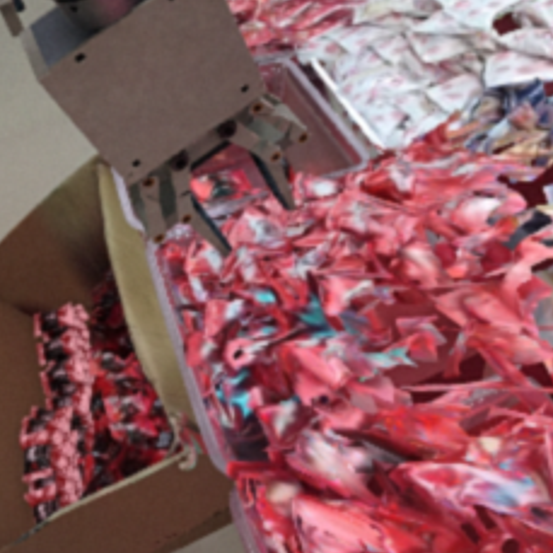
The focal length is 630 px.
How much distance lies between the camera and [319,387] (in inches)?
12.13

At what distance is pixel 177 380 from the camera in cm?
55.9

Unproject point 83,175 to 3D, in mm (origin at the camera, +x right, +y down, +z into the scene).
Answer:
(-244, -123, 757)

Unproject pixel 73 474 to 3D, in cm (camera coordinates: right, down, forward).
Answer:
(-24.1, 24.0, 69.9)

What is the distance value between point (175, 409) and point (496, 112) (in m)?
0.356

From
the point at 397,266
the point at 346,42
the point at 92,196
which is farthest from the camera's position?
the point at 92,196

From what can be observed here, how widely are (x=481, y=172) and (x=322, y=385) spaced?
17.0 centimetres

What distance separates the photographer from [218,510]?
0.625m

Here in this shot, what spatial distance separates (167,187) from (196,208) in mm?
20

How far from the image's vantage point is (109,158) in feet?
0.887

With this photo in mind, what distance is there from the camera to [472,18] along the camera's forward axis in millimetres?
476

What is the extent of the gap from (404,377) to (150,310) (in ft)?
1.086

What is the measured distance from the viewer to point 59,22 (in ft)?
0.762

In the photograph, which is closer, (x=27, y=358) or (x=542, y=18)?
(x=542, y=18)

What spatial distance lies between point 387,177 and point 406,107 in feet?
0.513

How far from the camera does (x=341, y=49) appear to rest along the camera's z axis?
581 mm

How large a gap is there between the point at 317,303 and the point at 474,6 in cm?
32.2

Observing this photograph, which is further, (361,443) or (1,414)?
(1,414)

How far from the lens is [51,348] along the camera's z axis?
0.835 metres

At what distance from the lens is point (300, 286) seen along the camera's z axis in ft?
1.154

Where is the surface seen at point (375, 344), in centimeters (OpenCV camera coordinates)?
(5.2, 3.7, 33.1)

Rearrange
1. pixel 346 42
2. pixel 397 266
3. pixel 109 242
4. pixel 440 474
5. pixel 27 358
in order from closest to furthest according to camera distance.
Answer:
pixel 440 474, pixel 397 266, pixel 346 42, pixel 109 242, pixel 27 358

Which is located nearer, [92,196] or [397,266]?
[397,266]
